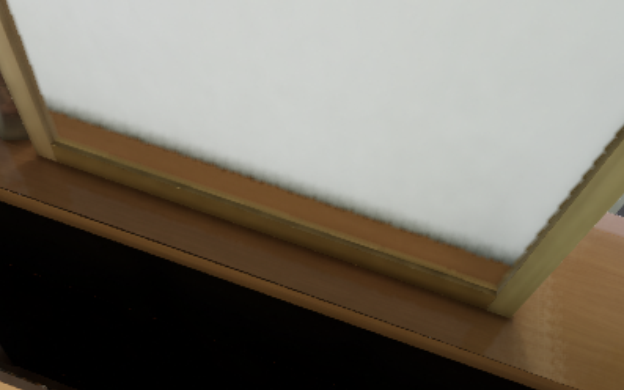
(1) Based on this photo, what's the distance between point (554, 356) and point (234, 84) in centimeters? Round it. Answer in a sentence.
Solution: I'd say 64 centimetres.
(2) Based on this photo, what's the distance between point (274, 192) and point (502, 261) in centimeters? Round it. Answer in a sentence.
Solution: I'd say 38 centimetres.
(3) Based on this photo, what's the distance between point (348, 299) and point (439, 337) in centimeters? Round it. Answer in a sentence.
Solution: I'd say 15 centimetres.
(4) i need the depth for point (502, 261)
Report lengths in centimeters. Round it. Answer in a sentence.
Solution: I'd say 65 centimetres.
(5) From the camera, how far is point (234, 84) in centimeters? Round it. Tell me briefly.
Solution: Roughly 59 centimetres.
(6) Check whether the distance from the camera to point (439, 337) is below 40 centimetres. Answer yes or no.
Solution: no
(7) depth of point (554, 356)
Report lengths in centimeters. Round it. Tell me briefly.
Solution: Roughly 67 centimetres.
